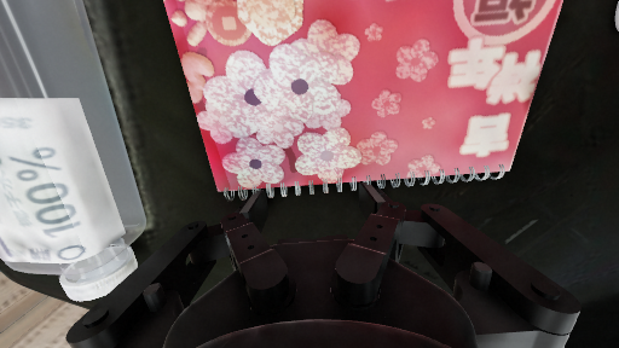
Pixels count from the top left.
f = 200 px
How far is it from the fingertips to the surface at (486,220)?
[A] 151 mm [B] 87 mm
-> A
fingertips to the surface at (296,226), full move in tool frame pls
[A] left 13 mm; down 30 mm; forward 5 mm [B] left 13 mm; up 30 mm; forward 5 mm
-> A
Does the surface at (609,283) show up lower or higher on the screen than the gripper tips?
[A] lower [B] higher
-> A
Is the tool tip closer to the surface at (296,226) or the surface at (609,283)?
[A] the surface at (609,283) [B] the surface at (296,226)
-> B
